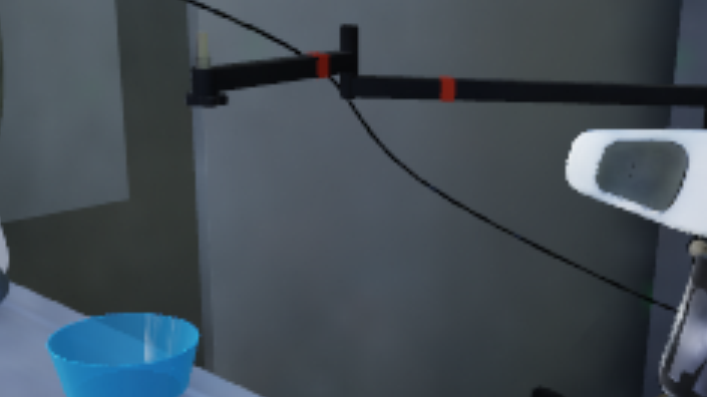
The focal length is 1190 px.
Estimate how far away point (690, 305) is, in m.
0.405
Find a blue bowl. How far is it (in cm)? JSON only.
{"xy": [145, 350], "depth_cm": 103.7}
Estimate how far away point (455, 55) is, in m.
2.219
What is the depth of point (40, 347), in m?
1.079
